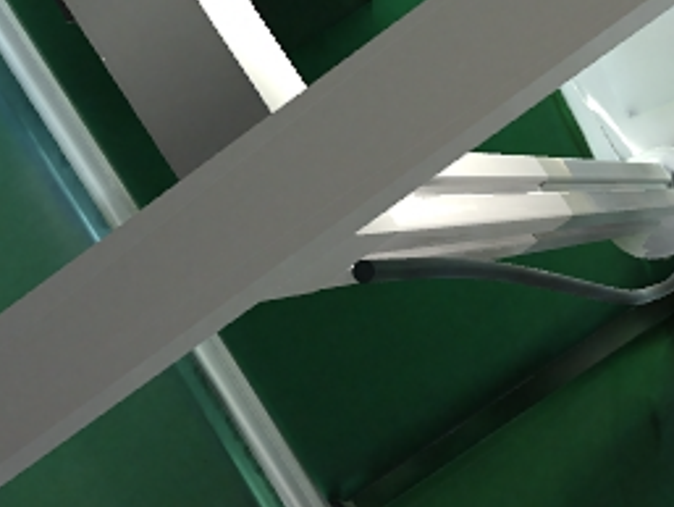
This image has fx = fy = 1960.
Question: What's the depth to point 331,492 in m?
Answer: 1.81 m

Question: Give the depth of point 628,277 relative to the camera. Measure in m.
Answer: 1.71 m

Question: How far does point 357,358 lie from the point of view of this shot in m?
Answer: 1.79 m

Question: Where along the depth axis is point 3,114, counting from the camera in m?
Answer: 1.89 m

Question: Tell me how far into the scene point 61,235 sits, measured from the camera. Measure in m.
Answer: 1.87 m

